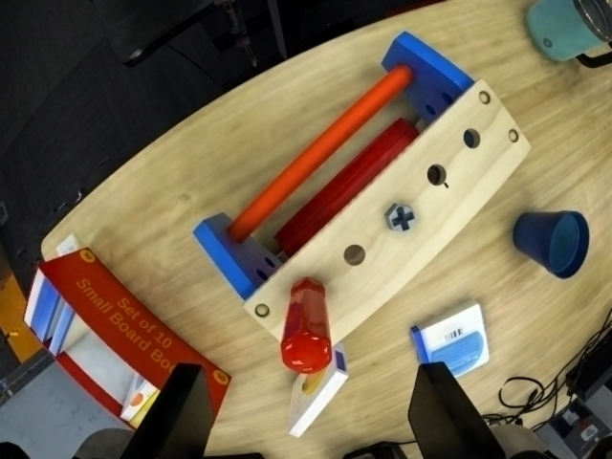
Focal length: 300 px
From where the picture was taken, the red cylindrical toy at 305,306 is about 6.0 inches away.
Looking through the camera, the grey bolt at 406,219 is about 7.5 inches away.
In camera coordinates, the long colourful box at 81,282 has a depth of 10.8 inches.
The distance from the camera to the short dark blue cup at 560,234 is 10.8 inches.
